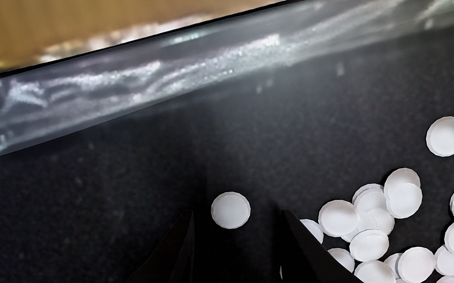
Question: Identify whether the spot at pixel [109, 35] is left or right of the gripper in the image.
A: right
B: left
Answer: B

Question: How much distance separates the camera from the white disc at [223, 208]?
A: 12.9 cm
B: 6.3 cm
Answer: A

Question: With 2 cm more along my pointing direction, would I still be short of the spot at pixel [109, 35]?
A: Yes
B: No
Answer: A

